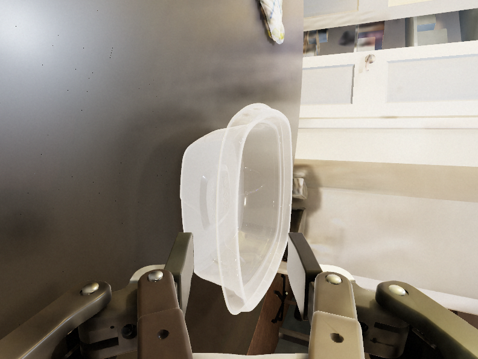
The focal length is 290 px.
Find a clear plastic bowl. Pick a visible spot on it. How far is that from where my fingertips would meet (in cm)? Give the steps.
Where the fingertips would meet: pixel (241, 249), depth ~ 14.5 cm
Clear plastic bowl: pixel (245, 202), depth ~ 34.8 cm
Ahead = object depth - fingertip depth = 34.8 - 14.5 = 20.3 cm
Right of the fingertips ~ 1.1 cm
Down from the fingertips ~ 0.5 cm
Total distance = sqrt(ahead**2 + right**2 + down**2) = sqrt(20.3**2 + 1.1**2 + 0.5**2) = 20.3 cm
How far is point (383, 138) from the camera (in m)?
1.676
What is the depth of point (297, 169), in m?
1.990
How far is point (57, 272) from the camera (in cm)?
13.9
